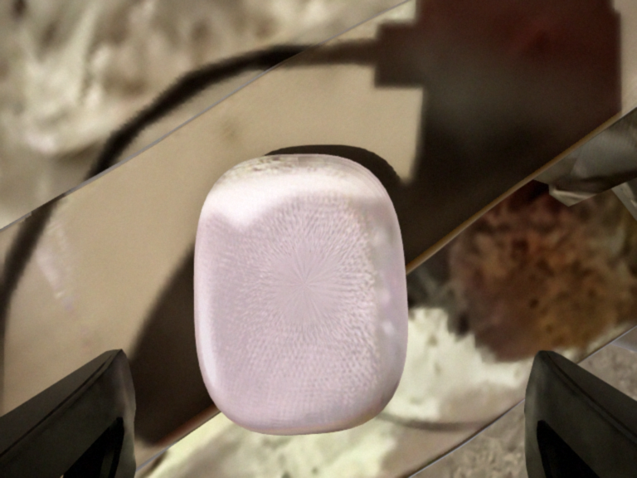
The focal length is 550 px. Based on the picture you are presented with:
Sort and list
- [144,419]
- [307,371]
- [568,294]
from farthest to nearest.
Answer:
[568,294] → [144,419] → [307,371]

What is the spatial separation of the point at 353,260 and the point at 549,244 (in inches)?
8.61

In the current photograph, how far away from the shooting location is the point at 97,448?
93 millimetres

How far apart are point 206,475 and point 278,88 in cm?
21.9

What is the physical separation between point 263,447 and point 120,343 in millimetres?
171

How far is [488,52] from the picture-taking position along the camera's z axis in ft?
0.523

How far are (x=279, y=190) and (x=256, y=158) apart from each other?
0.012 meters

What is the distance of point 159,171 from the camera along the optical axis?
145mm

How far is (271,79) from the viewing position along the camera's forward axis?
15.1cm

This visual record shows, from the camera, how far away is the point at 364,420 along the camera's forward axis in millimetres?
120

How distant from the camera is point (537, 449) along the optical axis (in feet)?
0.306

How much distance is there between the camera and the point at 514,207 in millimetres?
304

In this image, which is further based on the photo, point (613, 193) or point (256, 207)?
point (613, 193)

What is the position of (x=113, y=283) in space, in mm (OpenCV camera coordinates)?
(-52, 11, 140)

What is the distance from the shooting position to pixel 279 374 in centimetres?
11.4

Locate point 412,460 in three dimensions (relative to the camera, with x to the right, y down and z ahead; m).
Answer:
(0.049, 0.117, 0.289)
